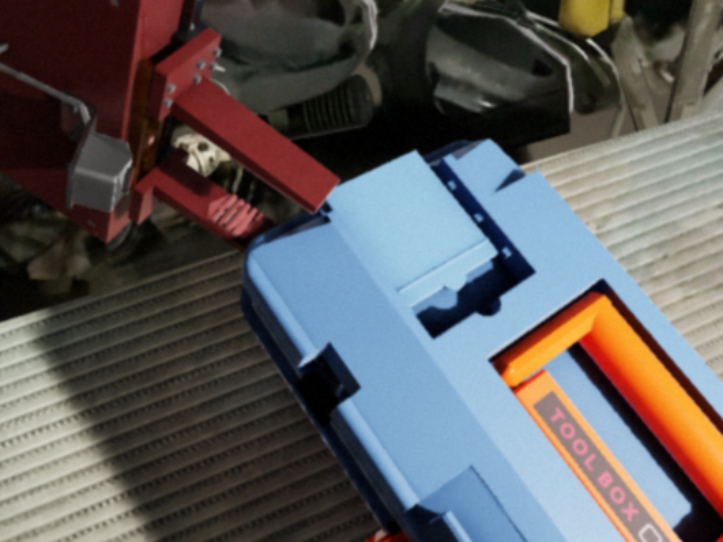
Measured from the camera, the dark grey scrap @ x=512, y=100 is 771mm away.
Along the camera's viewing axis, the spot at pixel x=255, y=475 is 423mm out.
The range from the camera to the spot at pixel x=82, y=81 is 272mm.
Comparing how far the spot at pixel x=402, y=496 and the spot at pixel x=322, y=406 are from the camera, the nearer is the spot at pixel x=402, y=496.
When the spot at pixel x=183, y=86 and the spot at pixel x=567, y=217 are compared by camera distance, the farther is the spot at pixel x=567, y=217.
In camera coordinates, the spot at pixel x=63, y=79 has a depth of 277mm.
